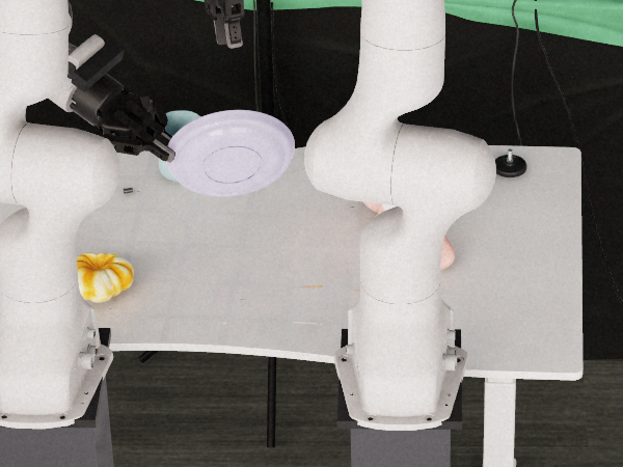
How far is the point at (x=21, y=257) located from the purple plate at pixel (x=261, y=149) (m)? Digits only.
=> 0.49
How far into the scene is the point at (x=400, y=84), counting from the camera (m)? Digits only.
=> 3.36
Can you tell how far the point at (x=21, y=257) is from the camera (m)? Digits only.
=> 3.53
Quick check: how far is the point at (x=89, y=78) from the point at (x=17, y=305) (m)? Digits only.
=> 0.41
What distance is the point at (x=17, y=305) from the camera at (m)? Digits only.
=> 3.58
